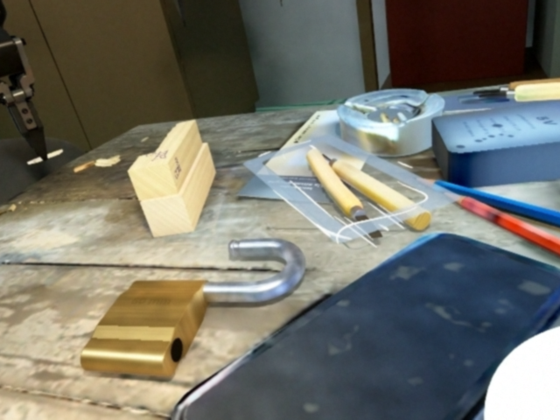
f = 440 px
Input: Give the range difference of the round ashtray at (392, 134) relative to the blue-grey box at (496, 146). Use inches. Format: JSON
Output: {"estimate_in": 2.7}
Input: Give the range difference of the plain pale wood block at (167, 221) relative to the brass padlock at (149, 347). Use inches. Format: JSON
Output: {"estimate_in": 4.7}
Input: Give the range difference of the surface at (201, 87) relative to the surface at (360, 96). Use inches. Format: JSON
Output: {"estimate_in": 34.9}
Input: Give the range difference of the pale carved wood block at (182, 146) relative to the surface at (359, 337). Use inches. Format: JSON
Output: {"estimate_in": 5.8}
Input: Give the range difference of the surface at (319, 95) relative to the surface at (315, 355). Use inches. Format: JSON
Output: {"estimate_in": 57.0}
Input: How far away from the viewer does the surface at (455, 48) sit in inches? Format: JSON
Output: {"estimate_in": 43.9}
